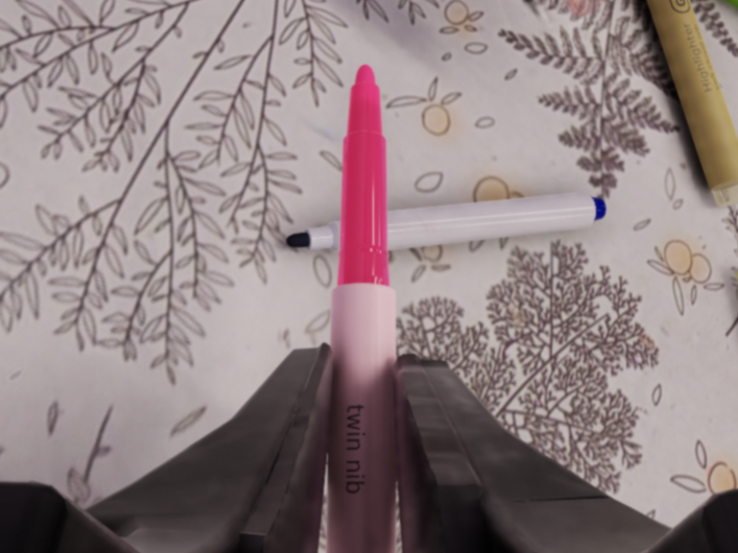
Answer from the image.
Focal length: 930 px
From where the picture was taken, the white pen seen at (505,215) is about 228 mm away.
Measured from the camera, the farther of the spot at pixel (184,105) and the yellow pen seen at (731,190) is the yellow pen seen at (731,190).
In this image, the depth of the spot at pixel (230,31) is roughly 222 mm.
The spot at pixel (113,92) is at a depth of 206 mm.
In this image, the depth of the spot at pixel (451,358) is roughly 222 mm.
